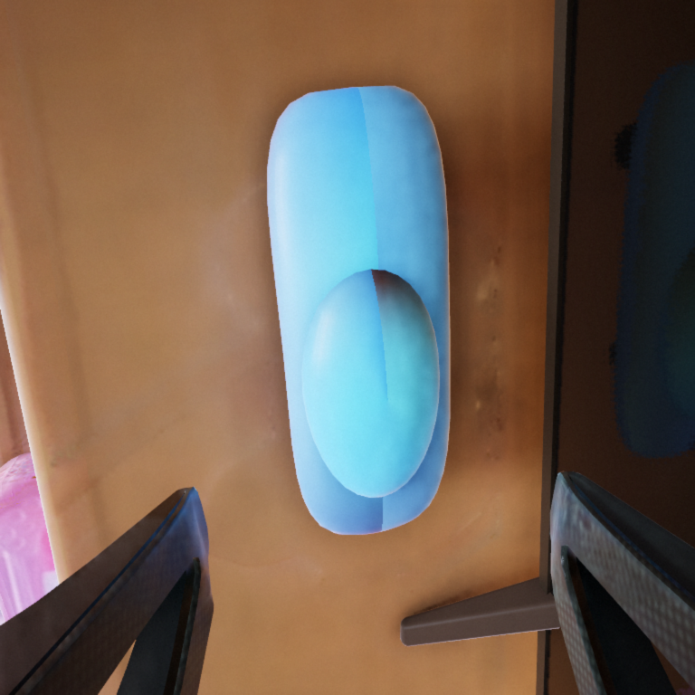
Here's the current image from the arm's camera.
| depth to the point at (675, 301) (m) | 0.115 |
| distance between the point at (51, 337) and the point at (33, 671) (m) | 0.119 |
| depth to the pale blue toy car @ (341, 192) (m) | 0.127 |
| farthest of the point at (278, 616) and the point at (57, 339) | point at (278, 616) |
| the point at (51, 337) depth (from camera) (m) | 0.153 |
| farther from viewpoint the point at (408, 628) vs the point at (470, 99) | point at (408, 628) |
| dist the pale blue toy car @ (341, 192) to the point at (470, 99) (m) | 0.063 |
